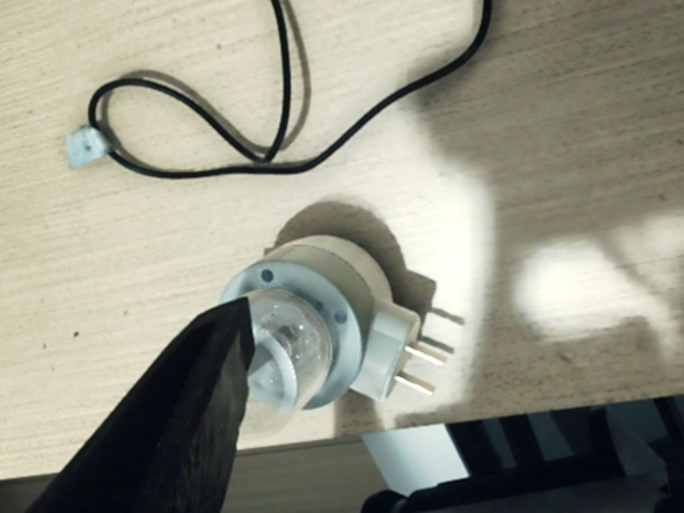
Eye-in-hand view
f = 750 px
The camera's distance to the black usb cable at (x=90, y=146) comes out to 32 centimeters.
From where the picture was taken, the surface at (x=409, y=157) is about 28 centimeters away.
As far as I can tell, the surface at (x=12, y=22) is 32 centimeters from the camera.
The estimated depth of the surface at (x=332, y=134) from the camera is 29 centimeters.
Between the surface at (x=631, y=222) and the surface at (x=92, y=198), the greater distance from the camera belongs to the surface at (x=92, y=198).
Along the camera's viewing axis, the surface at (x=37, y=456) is 38 centimeters out.
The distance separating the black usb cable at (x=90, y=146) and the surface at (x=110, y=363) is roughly 10 centimeters.
